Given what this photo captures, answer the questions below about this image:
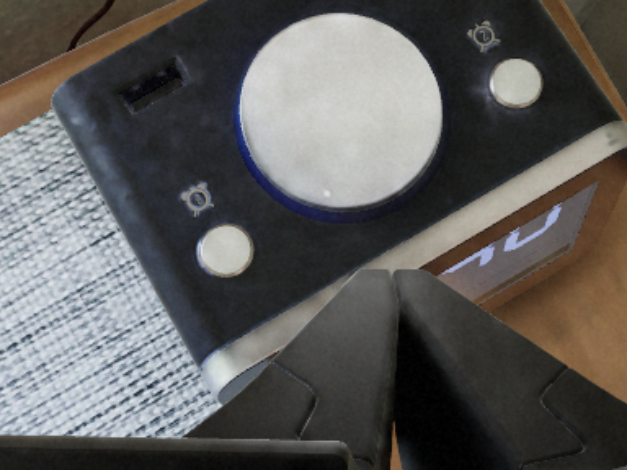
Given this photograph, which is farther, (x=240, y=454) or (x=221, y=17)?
(x=221, y=17)

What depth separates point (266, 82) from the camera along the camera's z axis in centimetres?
16.5

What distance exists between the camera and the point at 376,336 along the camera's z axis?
8.2 centimetres

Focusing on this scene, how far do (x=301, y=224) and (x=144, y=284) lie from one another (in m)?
0.076

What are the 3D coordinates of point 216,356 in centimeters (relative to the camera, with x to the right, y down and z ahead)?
(-1.8, 2.3, 15.9)

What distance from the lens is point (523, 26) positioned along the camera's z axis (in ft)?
0.556

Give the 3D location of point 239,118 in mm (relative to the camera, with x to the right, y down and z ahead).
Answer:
(-14, -23, 166)

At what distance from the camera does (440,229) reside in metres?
0.162

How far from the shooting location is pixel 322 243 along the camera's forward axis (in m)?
0.162

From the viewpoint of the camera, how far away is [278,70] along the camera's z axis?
6.51 inches

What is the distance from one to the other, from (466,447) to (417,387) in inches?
0.67

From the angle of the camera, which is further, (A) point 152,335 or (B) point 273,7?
(A) point 152,335

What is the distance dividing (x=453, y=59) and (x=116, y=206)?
72 mm

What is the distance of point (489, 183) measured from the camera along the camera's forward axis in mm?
164

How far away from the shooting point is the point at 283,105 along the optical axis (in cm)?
16.4

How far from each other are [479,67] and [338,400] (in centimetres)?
11.4

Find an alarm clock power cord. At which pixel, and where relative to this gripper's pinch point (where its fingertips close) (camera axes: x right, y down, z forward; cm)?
(82,30), offset (-8.7, -7.9, 17.4)

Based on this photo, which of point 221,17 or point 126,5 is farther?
point 126,5
